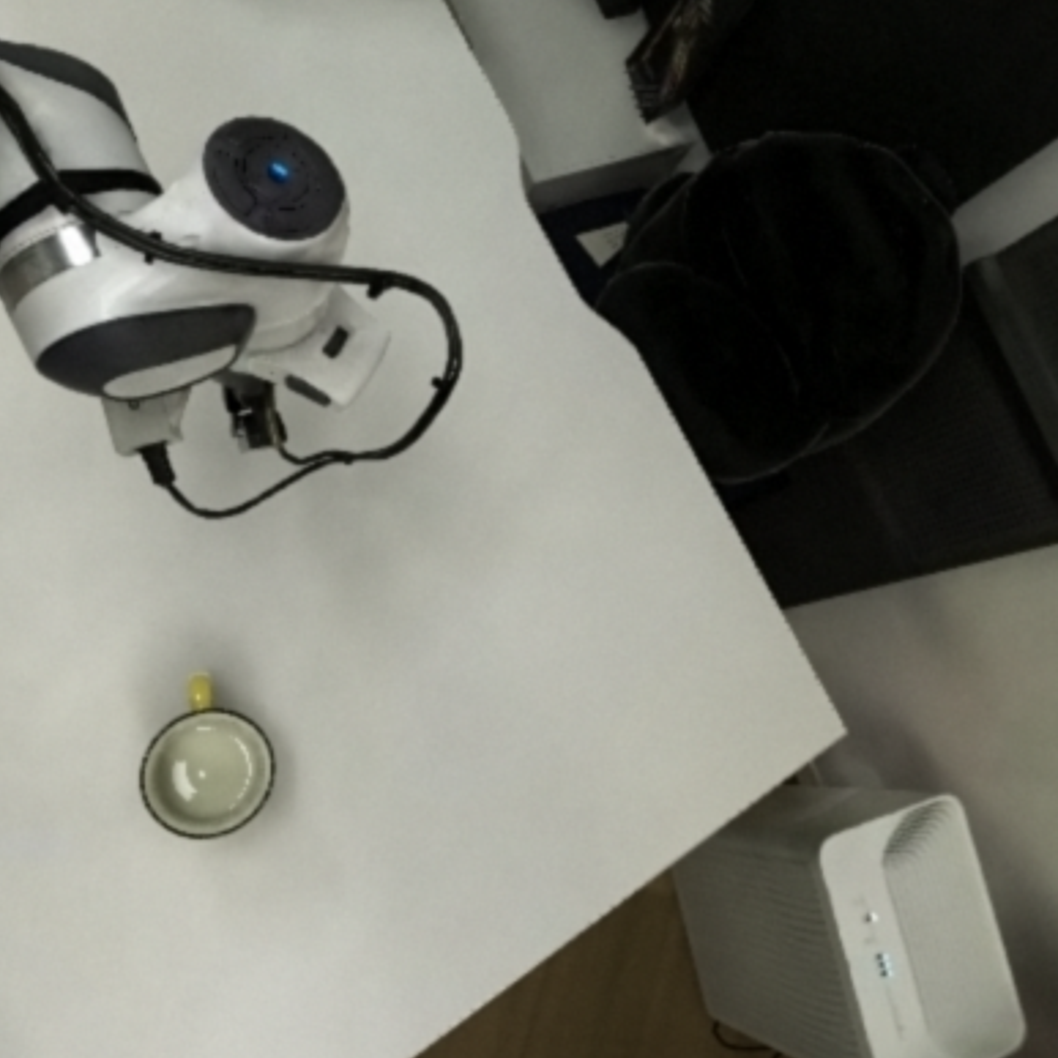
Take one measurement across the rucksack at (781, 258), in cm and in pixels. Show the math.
Real size ≈ 32.8 cm
Endpoints: (712, 155), (882, 409)
Size in the image = sqrt((882 - 712)^2 + (409 - 155)^2) = 306 px
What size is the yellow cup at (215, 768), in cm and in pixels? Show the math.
Real size ≈ 9.5 cm
Endpoints: (158, 735), (267, 798)
Size in the image = sqrt((267 - 158)^2 + (798 - 735)^2) = 126 px
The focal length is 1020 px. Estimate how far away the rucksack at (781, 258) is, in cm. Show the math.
Depth = focal length * real size / size in the image = 1020 * 32.8 / 306 = 109.3 cm
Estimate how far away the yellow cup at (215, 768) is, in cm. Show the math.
Depth = focal length * real size / size in the image = 1020 * 9.5 / 126 = 76.9 cm
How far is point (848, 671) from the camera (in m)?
1.614
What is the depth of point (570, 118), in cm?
133.1
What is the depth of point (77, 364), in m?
0.504
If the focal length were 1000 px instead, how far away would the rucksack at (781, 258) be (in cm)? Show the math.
Depth = focal length * real size / size in the image = 1000 * 32.8 / 306 = 107.2 cm
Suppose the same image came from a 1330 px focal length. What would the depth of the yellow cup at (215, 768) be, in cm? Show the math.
Depth = focal length * real size / size in the image = 1330 * 9.5 / 126 = 100.3 cm
